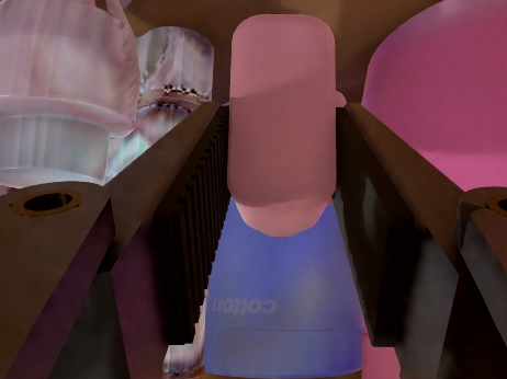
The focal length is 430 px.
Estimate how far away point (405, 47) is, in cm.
13.7
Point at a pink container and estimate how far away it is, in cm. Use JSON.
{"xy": [302, 117], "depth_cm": 9.4}
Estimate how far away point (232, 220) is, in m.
0.19
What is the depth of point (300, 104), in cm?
9.5
